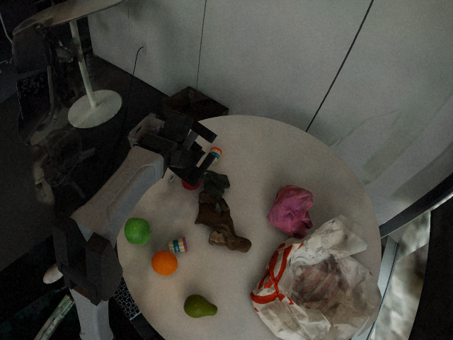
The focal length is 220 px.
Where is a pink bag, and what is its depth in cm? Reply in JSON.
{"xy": [296, 220], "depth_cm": 66.6}
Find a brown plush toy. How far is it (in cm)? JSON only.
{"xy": [227, 230], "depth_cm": 60.7}
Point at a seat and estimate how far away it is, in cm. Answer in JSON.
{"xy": [28, 54], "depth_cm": 75.0}
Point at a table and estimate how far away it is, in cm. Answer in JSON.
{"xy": [101, 111], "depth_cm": 186.3}
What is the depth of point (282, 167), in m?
0.849
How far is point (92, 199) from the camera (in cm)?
27.0
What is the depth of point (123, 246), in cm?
57.9
